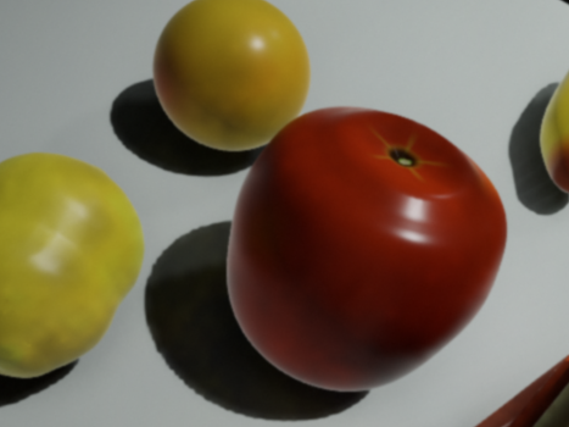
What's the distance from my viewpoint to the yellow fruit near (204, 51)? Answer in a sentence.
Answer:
The depth is 19.6cm.
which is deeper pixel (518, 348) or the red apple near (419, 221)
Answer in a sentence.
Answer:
Pixel (518, 348) is further.
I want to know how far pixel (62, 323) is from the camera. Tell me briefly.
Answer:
13.3cm.
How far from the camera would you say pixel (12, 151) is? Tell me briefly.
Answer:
Close to 20.7cm.
